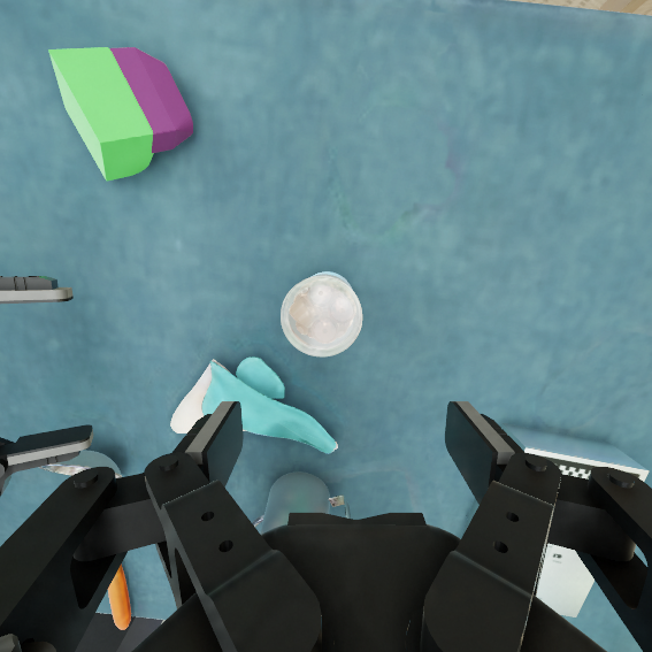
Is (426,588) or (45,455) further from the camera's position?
(45,455)

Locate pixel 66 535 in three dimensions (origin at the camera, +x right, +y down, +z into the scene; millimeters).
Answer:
(-54, 44, 67)

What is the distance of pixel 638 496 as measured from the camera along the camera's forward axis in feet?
0.25

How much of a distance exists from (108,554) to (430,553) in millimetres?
80

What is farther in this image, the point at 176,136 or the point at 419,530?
the point at 176,136

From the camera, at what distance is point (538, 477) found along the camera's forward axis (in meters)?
0.08

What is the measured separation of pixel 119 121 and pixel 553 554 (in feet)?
1.79

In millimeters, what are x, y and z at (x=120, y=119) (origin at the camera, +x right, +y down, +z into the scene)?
(-150, -151, 243)

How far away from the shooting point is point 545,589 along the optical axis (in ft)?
1.08

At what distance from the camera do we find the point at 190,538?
6.0 cm

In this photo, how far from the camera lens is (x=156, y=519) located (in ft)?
0.28

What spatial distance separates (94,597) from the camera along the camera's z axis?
2.94 inches

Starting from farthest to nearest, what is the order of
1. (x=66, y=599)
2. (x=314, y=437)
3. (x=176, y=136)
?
1. (x=314, y=437)
2. (x=176, y=136)
3. (x=66, y=599)

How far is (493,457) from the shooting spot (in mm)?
96

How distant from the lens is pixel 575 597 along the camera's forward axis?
0.33 metres

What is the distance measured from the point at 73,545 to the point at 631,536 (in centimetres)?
12.1

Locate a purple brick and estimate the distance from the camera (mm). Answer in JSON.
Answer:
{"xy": [159, 91], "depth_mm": 258}
